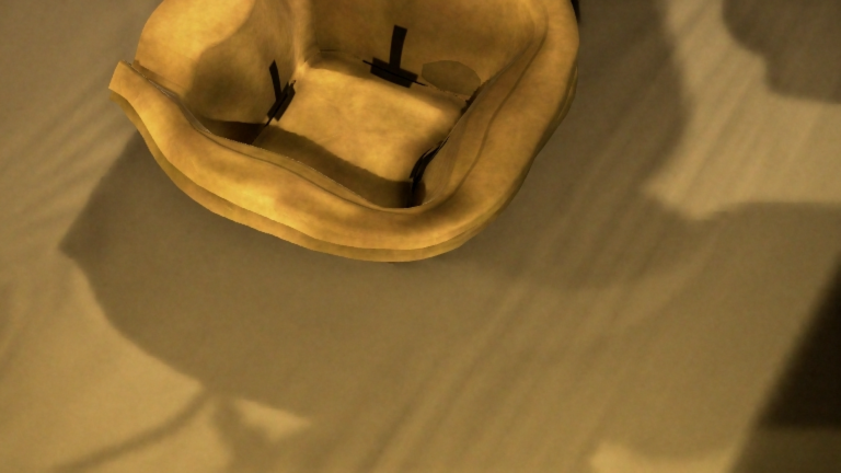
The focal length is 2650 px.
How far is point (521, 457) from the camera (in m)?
0.70
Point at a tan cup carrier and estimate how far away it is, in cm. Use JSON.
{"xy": [189, 89], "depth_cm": 71.8}
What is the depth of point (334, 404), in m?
0.71
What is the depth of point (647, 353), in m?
0.72
